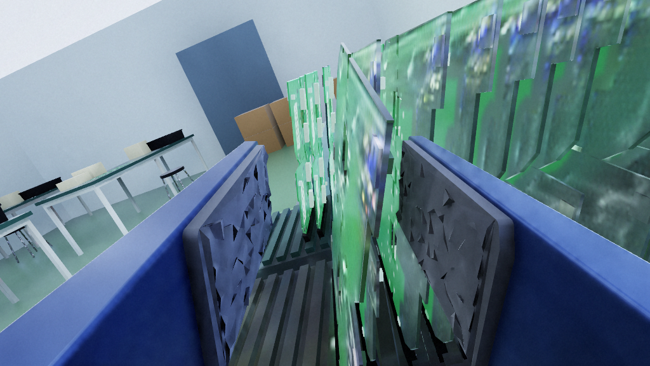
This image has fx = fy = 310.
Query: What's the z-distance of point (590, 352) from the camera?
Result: 2.9 centimetres.
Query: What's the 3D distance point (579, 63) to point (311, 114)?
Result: 20.1 centimetres.
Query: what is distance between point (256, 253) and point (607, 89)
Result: 15.0 centimetres.
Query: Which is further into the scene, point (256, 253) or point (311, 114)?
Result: Point (311, 114).
